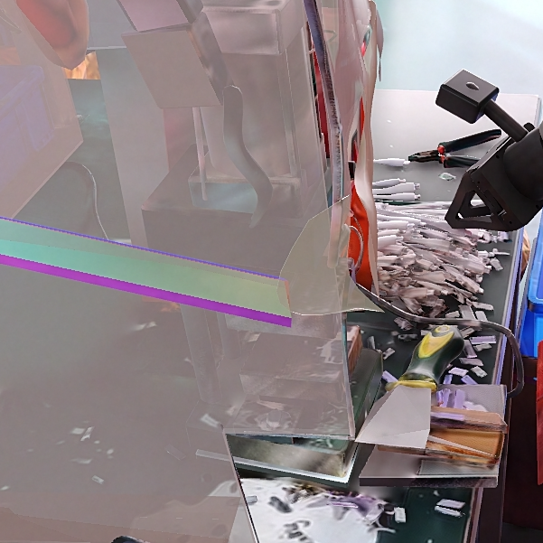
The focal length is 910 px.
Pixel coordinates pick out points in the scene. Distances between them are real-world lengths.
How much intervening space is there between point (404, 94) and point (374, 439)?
0.690 m

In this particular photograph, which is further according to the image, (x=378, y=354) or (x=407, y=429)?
(x=378, y=354)

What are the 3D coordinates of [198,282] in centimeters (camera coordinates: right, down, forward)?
(-4.1, 0.6, 51.6)

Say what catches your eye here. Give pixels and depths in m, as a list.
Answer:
- white cable [461, 230]: 0.895 m
- black pliers [427, 154]: 1.103 m
- green yellow putty knife [396, 427]: 0.699 m

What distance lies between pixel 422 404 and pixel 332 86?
36.3 cm

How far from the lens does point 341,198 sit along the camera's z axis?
1.542 ft

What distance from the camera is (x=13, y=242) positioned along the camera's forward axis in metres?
0.520

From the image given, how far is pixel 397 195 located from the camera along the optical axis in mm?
1043

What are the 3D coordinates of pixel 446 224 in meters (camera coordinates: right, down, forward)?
(0.173, -0.046, 0.903)

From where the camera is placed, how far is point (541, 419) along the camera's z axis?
65.8 cm

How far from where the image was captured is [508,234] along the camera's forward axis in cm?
96.4

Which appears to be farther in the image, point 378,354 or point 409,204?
point 409,204

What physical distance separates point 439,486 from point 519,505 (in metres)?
0.894

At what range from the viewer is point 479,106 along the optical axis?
2.611 ft

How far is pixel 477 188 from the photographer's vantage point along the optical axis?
0.826 m

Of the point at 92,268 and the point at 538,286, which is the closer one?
the point at 92,268

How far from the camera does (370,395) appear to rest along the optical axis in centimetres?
76.3

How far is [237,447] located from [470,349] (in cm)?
24.0
